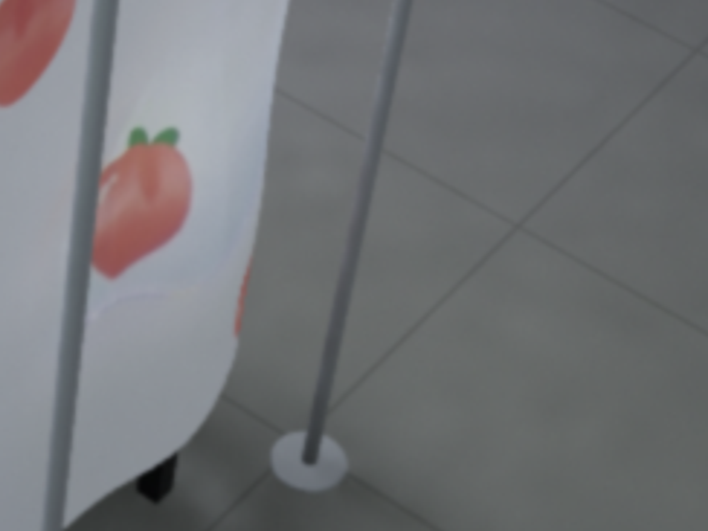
Seen from the camera, the point at x=616, y=509 lies at a depth of 11 feet.
Measured point to point, the point at x=622, y=13 and the point at x=326, y=140 are 2 feet apart.
The distance from the camera to the point at x=486, y=352 is 12 feet.
The estimated distance from the point at x=486, y=352 to the point at x=616, y=509 is 1 foot.
The depth of the point at x=291, y=306 is 12 feet.
For the point at x=410, y=474 versus the point at x=622, y=13, the deeper object is the point at x=622, y=13.
The camera sees the point at x=326, y=140 at a depth of 13 feet.
